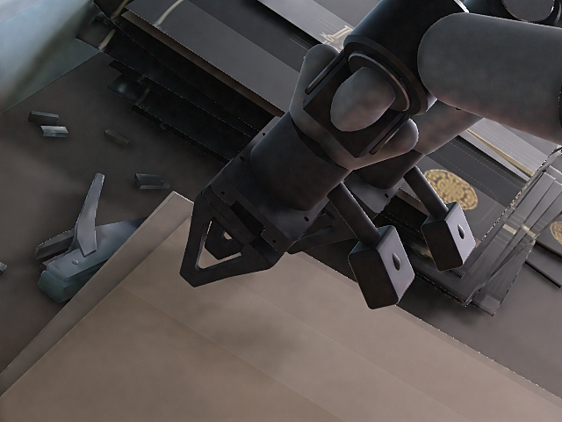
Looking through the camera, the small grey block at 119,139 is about 158 cm away.
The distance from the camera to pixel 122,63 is 164 cm.
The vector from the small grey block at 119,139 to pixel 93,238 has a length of 18 cm.
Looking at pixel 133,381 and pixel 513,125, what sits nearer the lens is pixel 513,125.
